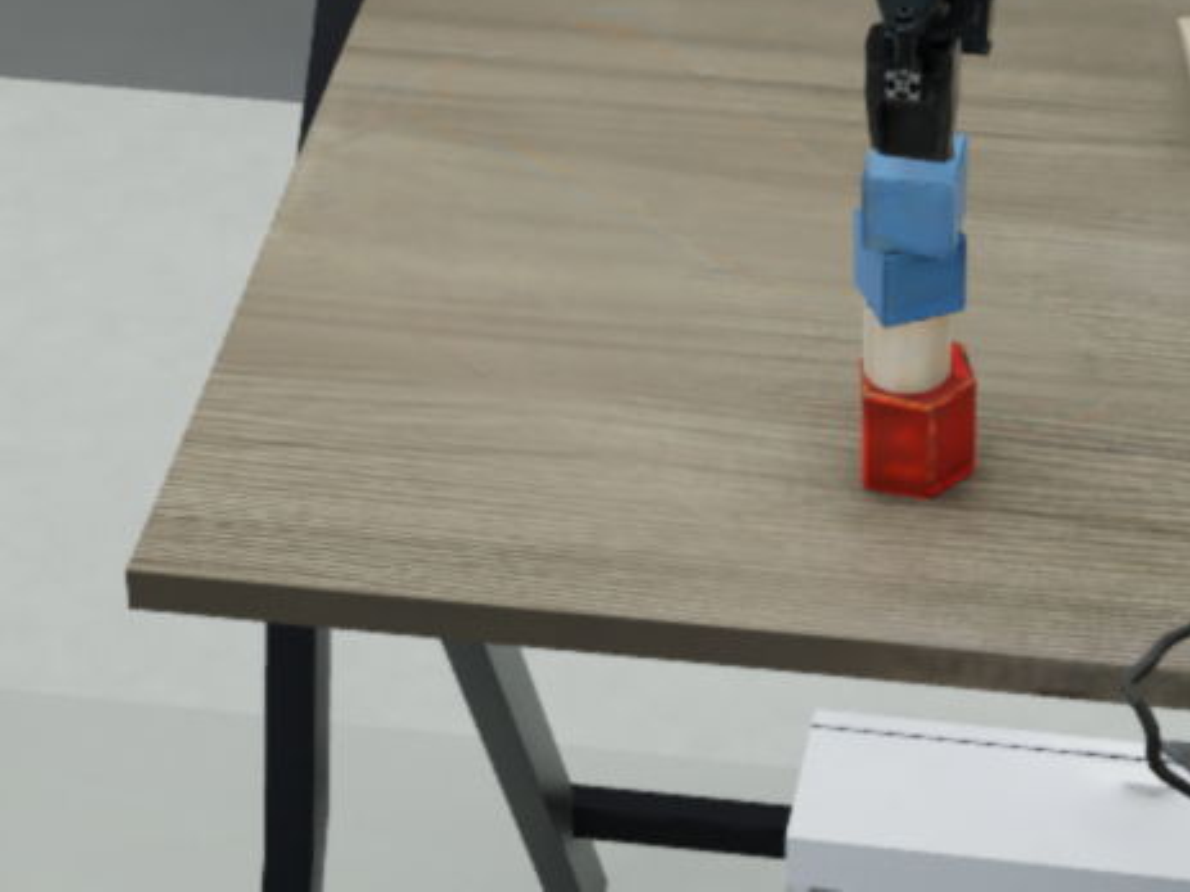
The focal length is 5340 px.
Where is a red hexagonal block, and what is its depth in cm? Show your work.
Position in the image: (926, 466)
Edges: (861, 420), (976, 420)
Size in the image = 976 - 861 = 115 px
Physical size: about 3.9 cm
Depth = focal length * physical size / size in the image = 5340 * 3.9 / 115 = 181.1 cm
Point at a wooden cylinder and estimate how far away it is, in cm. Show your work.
Position in the image: (888, 368)
Edges: (863, 345), (950, 345)
Size in the image = 950 - 863 = 87 px
Physical size: about 2.9 cm
Depth = focal length * physical size / size in the image = 5340 * 2.9 / 87 = 178.0 cm
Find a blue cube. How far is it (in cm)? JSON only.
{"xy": [903, 286], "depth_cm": 173.1}
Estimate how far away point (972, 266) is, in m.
1.886
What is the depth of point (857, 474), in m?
1.789
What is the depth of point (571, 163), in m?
1.939
